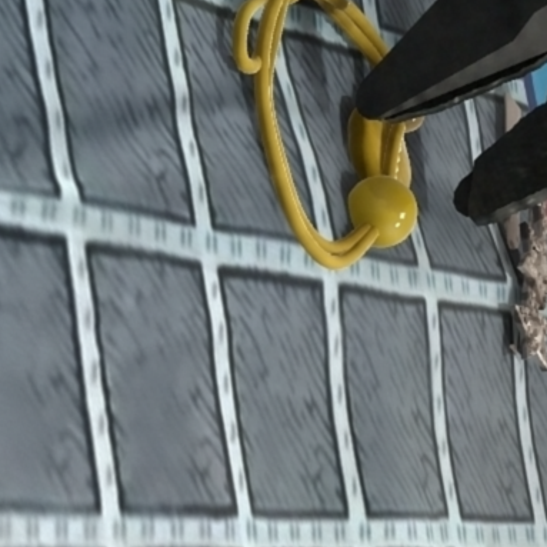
the yellow hair tie @ (384, 186) camera distance: 0.525 metres
line length the star hair clip @ (543, 277) to the yellow hair tie @ (384, 186): 0.069 metres
line length point (540, 166) to point (462, 37): 0.039 metres
3D dist point (306, 232) to point (373, 32): 0.054 metres
point (534, 259) camera depth: 0.582 metres
camera depth of point (523, 13): 0.511 metres
